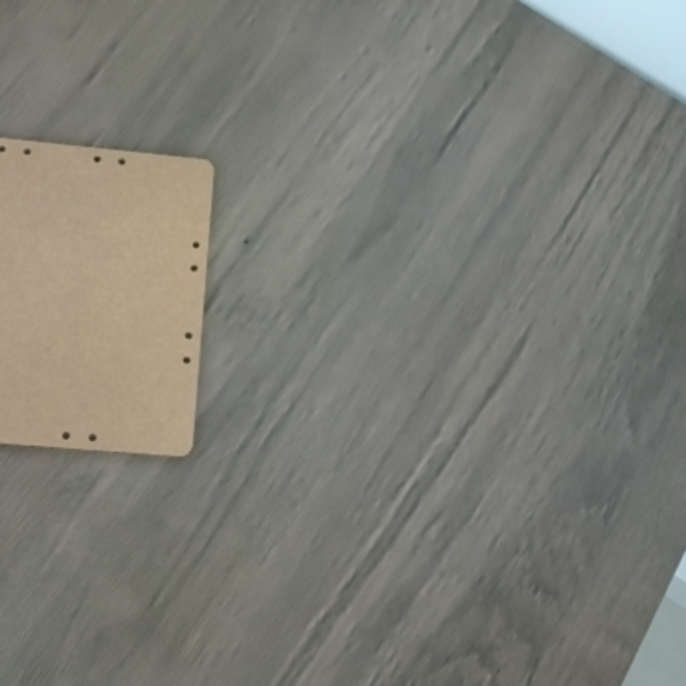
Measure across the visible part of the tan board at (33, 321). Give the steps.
Physical span ≈ 14.8 cm
Edge pixels: (24, 445), (48, 142)
Span in pixels = sqrt((48 - 24)^2 + (445 - 142)^2) = 304 px
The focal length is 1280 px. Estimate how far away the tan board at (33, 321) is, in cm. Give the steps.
Depth = focal length * physical span / span in pixels = 1280 * 14.8 / 304 = 62.3 cm
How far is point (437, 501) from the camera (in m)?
0.601
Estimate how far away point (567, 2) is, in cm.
69.5
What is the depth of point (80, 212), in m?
0.617
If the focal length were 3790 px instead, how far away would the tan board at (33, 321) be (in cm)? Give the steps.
Depth = focal length * physical span / span in pixels = 3790 * 14.8 / 304 = 184.5 cm
